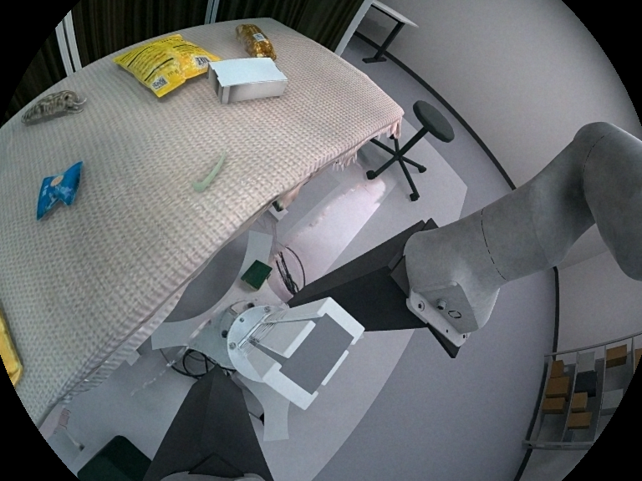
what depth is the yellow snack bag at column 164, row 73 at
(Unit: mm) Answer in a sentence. It's about 267 millimeters away.
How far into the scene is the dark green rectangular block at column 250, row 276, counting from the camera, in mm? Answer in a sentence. The camera is 798 millimeters from the dark green rectangular block at column 250, row 276.
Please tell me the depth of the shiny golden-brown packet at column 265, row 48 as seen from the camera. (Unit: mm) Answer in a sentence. The shiny golden-brown packet at column 265, row 48 sits about 398 millimeters away.
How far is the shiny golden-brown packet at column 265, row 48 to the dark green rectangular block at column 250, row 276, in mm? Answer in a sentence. That's roughly 703 millimeters.
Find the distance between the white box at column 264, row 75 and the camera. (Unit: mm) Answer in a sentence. Its depth is about 339 millimeters.
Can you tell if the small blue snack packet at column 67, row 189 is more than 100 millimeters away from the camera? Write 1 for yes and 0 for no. 1
